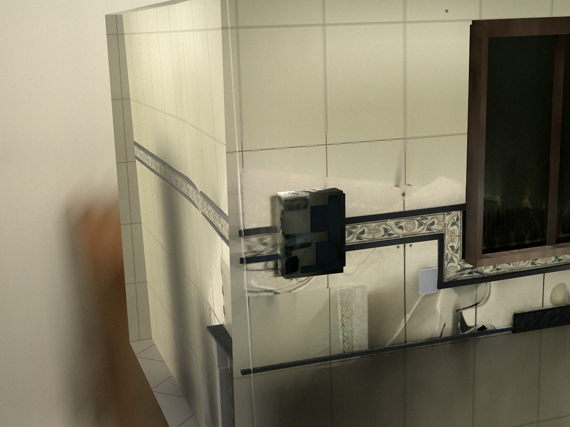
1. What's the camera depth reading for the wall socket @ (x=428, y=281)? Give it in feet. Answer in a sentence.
The wall socket @ (x=428, y=281) sits 11.9 feet from the camera.
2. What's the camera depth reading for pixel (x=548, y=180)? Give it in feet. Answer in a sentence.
Pixel (x=548, y=180) sits 12.0 feet from the camera.
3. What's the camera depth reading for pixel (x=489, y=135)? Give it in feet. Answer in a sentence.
Pixel (x=489, y=135) sits 11.6 feet from the camera.
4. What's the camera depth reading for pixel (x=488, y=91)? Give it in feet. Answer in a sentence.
Pixel (x=488, y=91) sits 11.5 feet from the camera.
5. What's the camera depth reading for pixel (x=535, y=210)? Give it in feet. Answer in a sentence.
Pixel (x=535, y=210) sits 12.1 feet from the camera.
